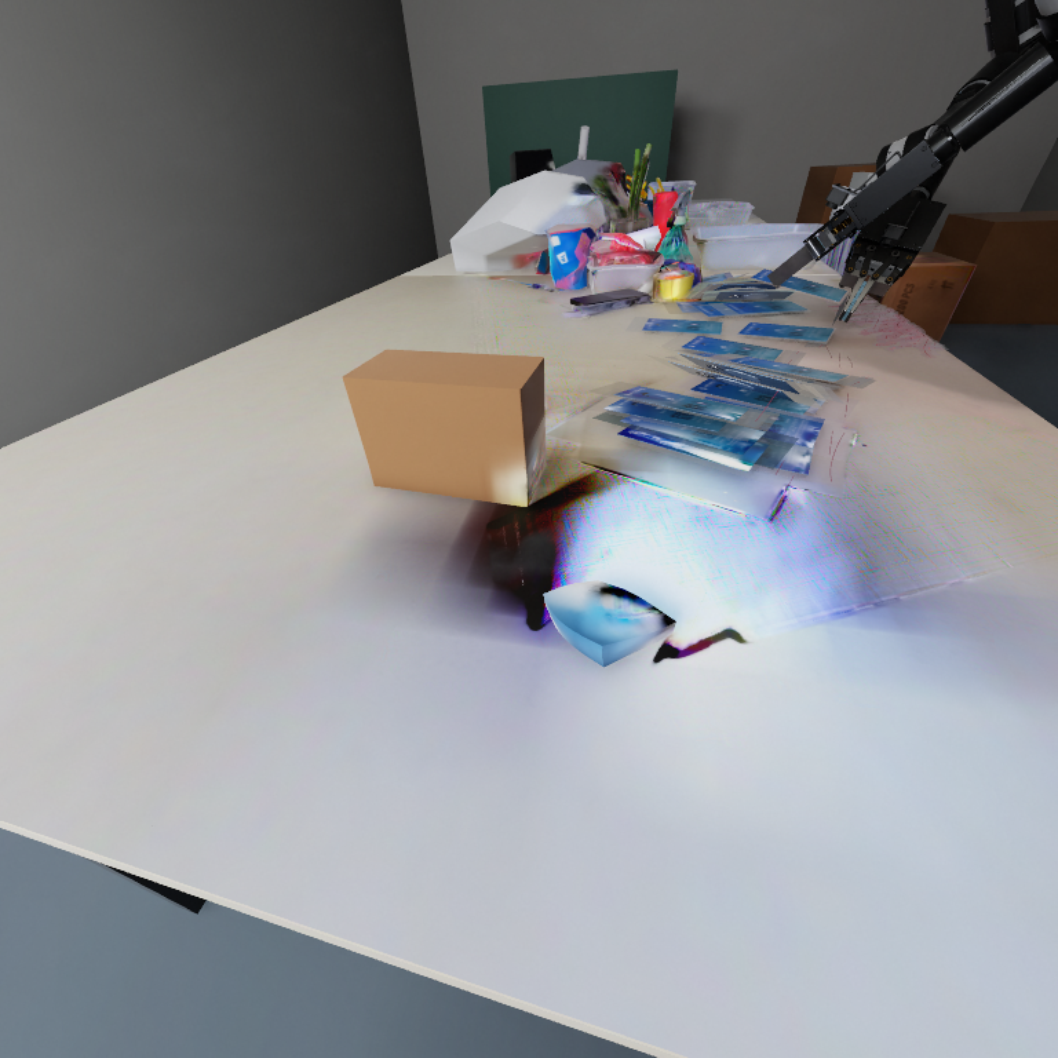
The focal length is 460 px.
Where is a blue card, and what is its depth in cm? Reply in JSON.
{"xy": [745, 306], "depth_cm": 90.6}
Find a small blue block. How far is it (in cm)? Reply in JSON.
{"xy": [587, 606], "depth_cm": 29.2}
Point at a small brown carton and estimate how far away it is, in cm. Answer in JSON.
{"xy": [492, 434], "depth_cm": 38.5}
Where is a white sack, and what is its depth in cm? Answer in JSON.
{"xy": [522, 237], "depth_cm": 116.3}
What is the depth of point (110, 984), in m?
0.725
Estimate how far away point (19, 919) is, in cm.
79.4
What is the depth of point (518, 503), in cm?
42.1
